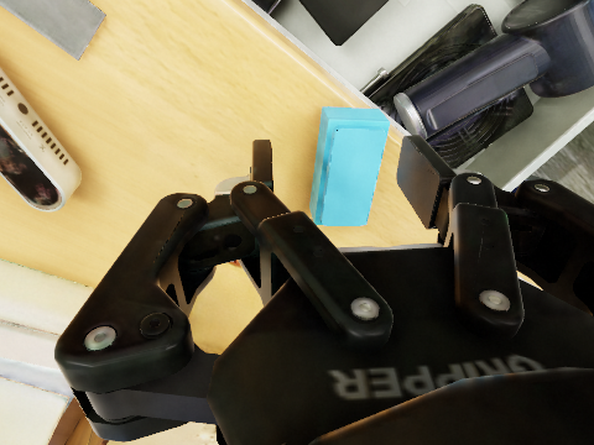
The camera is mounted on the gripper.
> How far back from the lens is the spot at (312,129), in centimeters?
21.8 centimeters
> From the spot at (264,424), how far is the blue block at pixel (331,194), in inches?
6.4 inches
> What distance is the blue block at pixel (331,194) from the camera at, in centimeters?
21.6 centimeters
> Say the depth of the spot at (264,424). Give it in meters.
0.063 meters
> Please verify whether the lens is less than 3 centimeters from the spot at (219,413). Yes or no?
no
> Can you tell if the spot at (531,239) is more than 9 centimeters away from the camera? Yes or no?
yes
